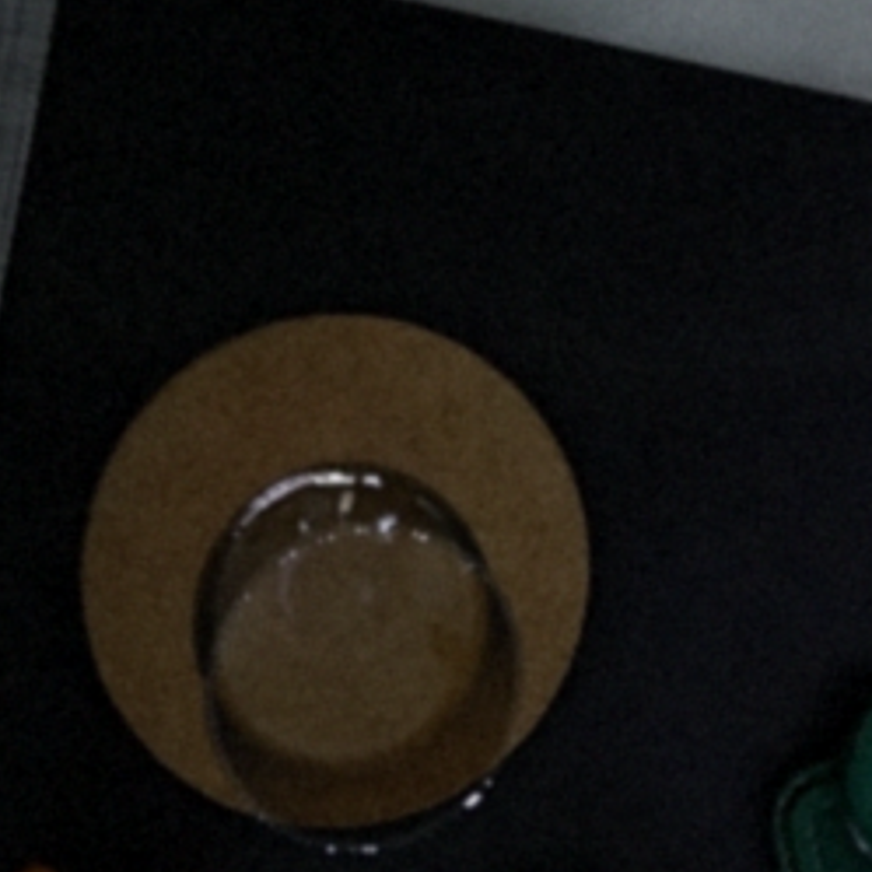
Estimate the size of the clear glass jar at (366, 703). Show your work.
Real size ≈ 9.7 cm
Edge pixels: (326, 462), (390, 846)
Size in pixels = √((390 − 326)² + (846 − 462)²) = 389 px
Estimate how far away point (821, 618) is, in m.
0.302
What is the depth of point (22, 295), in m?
0.259
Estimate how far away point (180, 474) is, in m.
0.256
